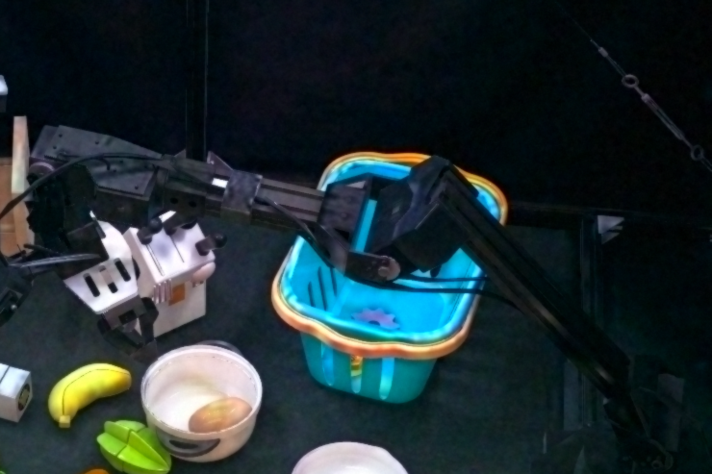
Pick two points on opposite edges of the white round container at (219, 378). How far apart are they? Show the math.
Actual size: about 11.7 cm
Edge pixels: (146, 419), (261, 386)
Size in pixels = sqrt((261 - 146)^2 + (419 - 386)^2) = 120 px
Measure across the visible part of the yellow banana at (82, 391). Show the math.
Actual size: about 8.5 cm
Edge pixels: (50, 413), (120, 367)
Size in pixels = sqrt((120 - 50)^2 + (413 - 367)^2) = 84 px
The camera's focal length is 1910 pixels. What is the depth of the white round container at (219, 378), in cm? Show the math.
Distance = focal length * actual size / size in pixels = 1910 * 11.7 / 120 = 186.2 cm
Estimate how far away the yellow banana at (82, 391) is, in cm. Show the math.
Distance = focal length * actual size / size in pixels = 1910 * 8.5 / 84 = 193.3 cm
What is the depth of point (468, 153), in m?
2.06
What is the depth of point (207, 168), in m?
1.62
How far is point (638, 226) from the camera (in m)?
2.08
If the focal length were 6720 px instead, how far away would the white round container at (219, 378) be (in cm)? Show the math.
Distance = focal length * actual size / size in pixels = 6720 * 11.7 / 120 = 655.2 cm
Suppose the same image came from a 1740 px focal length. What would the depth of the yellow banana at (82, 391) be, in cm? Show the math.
Distance = focal length * actual size / size in pixels = 1740 * 8.5 / 84 = 176.1 cm
